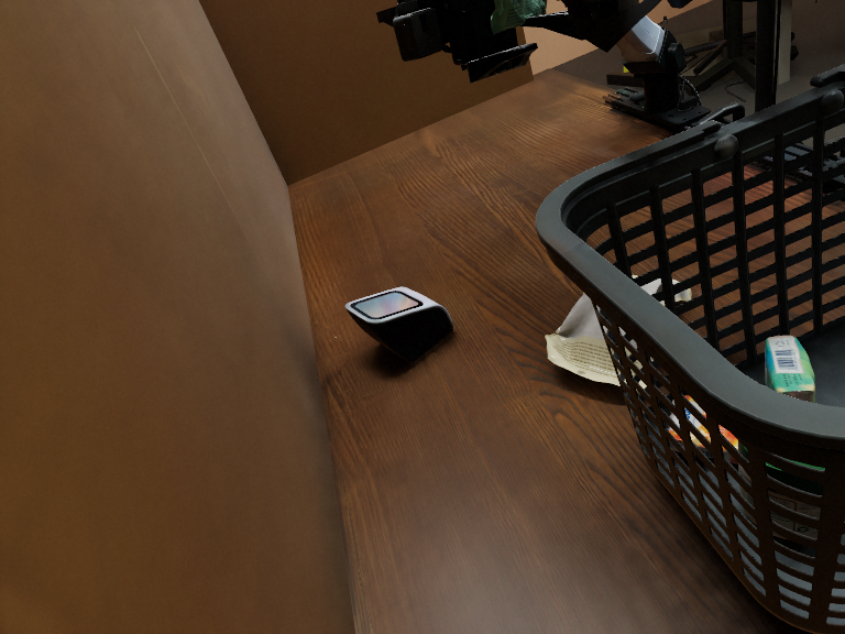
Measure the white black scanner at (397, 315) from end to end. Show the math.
Actual size ≈ 11.6 cm
Endpoints: (368, 296), (437, 342)
Size in the image = √((437 − 368)² + (342 − 296)²) = 83 px
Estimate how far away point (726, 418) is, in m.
0.26
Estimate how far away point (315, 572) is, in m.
0.48
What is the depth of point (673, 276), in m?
0.77
